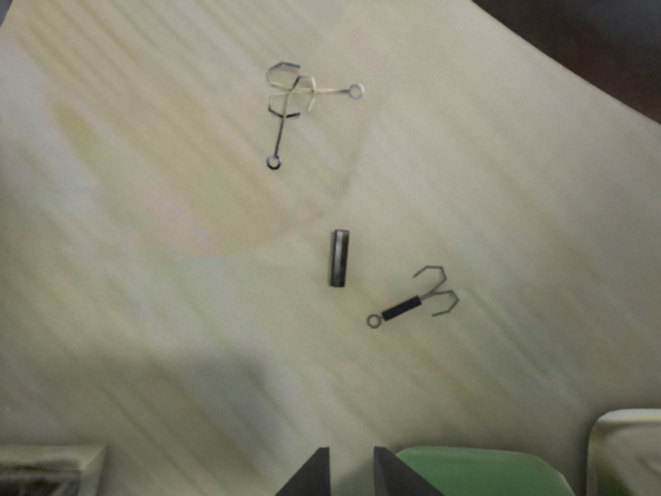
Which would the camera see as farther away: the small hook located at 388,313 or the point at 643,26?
point at 643,26

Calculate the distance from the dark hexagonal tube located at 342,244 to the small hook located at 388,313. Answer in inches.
1.0

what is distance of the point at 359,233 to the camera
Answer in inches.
7.0

